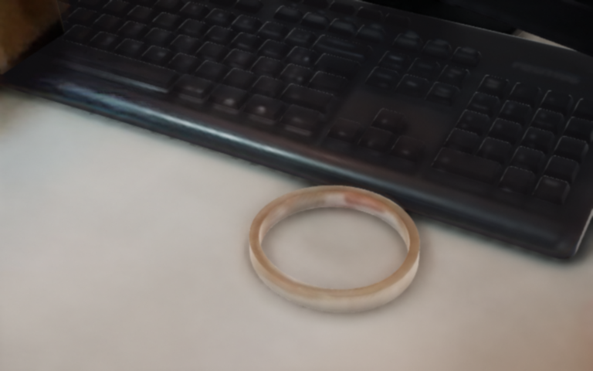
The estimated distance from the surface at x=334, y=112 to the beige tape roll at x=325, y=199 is 69 millimetres.
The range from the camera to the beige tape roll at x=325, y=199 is 640 millimetres.
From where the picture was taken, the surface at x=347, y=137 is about 665 millimetres away.
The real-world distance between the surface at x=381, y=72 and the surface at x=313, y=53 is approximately 46 millimetres.
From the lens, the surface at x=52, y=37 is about 735 millimetres away.
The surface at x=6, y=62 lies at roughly 712 millimetres from the camera.
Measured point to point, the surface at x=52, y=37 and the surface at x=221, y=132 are 138 millimetres apart.
